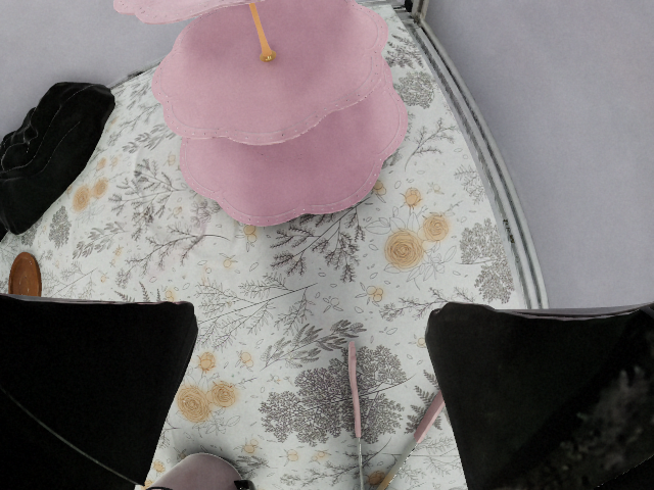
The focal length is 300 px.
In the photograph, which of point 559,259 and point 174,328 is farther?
point 559,259

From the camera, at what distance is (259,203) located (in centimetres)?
29.0

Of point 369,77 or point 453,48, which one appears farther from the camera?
point 453,48

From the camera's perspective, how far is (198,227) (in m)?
0.31

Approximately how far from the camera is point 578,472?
0.02m

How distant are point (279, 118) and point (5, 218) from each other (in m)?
0.51

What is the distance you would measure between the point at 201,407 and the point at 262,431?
70mm

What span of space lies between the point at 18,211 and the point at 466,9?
721 mm

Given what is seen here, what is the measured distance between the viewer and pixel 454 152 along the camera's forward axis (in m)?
0.31

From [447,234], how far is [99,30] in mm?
537

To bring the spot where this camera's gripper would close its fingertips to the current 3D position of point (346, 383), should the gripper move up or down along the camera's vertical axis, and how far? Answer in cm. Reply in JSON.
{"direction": "down", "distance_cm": 11.9}

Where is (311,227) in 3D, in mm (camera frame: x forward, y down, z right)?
(303, -18, -16)

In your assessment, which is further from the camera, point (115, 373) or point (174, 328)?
point (174, 328)

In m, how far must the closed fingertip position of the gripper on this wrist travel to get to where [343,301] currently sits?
0.21

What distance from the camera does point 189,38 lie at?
220mm

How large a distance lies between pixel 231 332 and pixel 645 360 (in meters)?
0.31

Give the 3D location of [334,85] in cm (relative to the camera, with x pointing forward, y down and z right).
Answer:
(19.9, -11.6, 0.6)

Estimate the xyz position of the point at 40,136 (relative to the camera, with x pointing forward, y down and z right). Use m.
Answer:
(0.289, -0.163, -0.428)

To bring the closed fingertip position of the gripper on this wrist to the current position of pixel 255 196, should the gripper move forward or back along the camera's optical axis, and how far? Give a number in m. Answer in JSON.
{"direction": "forward", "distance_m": 0.208}

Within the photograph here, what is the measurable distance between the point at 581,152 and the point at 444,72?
0.21 m

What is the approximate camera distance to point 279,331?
28.8 cm

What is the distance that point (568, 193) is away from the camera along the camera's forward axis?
0.25 m

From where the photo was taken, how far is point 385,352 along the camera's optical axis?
27.9cm

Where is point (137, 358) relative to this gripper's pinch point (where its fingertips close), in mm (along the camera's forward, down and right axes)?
(-30, 9, -36)

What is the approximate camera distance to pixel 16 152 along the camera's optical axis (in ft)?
0.93

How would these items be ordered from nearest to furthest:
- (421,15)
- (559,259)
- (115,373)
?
(115,373) → (559,259) → (421,15)

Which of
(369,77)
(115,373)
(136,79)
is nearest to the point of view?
(115,373)
